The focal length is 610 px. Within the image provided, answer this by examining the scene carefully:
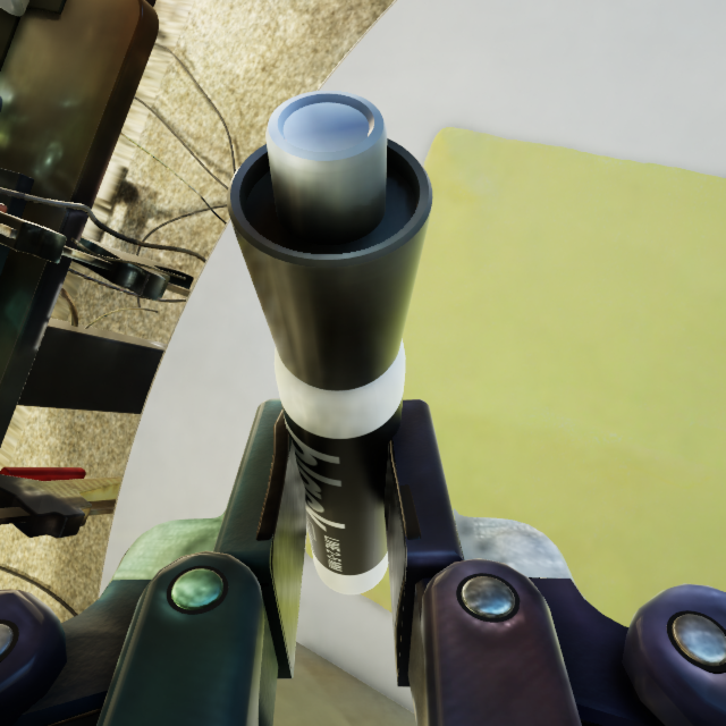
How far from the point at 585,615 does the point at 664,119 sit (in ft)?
1.250

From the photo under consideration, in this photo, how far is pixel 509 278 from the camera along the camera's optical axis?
1.275ft

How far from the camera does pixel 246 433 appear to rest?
465 millimetres

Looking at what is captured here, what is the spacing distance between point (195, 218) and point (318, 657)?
4.069 feet

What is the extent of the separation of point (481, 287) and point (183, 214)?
4.067 feet

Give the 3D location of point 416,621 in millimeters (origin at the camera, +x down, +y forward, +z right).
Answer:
(28, 66, 6)

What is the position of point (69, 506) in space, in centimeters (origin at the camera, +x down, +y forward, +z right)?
(12.7, 53.6, -25.9)

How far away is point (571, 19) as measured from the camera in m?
0.396

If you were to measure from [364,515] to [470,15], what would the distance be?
1.406ft

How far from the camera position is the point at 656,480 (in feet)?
1.113

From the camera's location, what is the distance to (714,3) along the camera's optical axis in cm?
36.1

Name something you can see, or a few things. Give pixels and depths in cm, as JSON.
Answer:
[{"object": "cord", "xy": [64, 205], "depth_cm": 44.7}]

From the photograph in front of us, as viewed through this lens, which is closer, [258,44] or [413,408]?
[413,408]

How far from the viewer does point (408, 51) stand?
1.460ft

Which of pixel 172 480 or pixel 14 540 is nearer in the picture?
pixel 172 480

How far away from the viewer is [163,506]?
490 millimetres

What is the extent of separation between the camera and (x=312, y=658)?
0.409 metres

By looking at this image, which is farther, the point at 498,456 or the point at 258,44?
the point at 258,44
